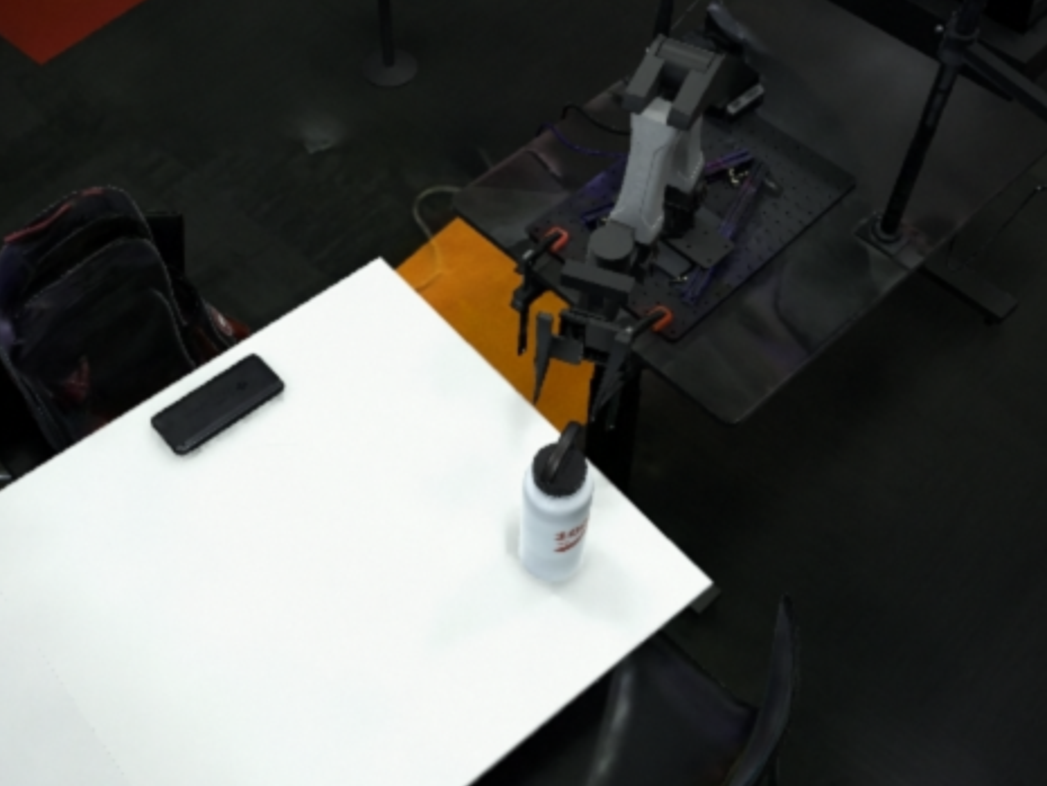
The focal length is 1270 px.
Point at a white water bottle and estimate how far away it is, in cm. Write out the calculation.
Position in the image: (552, 546)
Opposite edges: (520, 521), (587, 526)
Size in pixels = √((587 − 520)² + (526 − 521)²) = 67 px
Real size ≈ 8.8 cm
Depth = focal length × real size ÷ size in pixels = 1270 × 8.8 ÷ 67 = 166.8 cm
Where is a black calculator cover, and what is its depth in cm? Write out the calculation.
Position in the image: (190, 433)
Opposite edges: (164, 438), (272, 370)
Size in pixels = √((272 − 164)² + (438 − 370)²) = 128 px
Real size ≈ 19.0 cm
Depth = focal length × real size ÷ size in pixels = 1270 × 19.0 ÷ 128 = 188.5 cm
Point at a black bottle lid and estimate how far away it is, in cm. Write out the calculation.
Position in the image: (561, 476)
Opposite edges: (547, 443), (585, 481)
Size in pixels = √((585 − 547)² + (481 − 443)²) = 54 px
Real size ≈ 7.0 cm
Depth = focal length × real size ÷ size in pixels = 1270 × 7.0 ÷ 54 = 164.6 cm
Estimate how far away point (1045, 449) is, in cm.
271.6
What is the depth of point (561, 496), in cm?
157.8
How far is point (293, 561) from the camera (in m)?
1.769
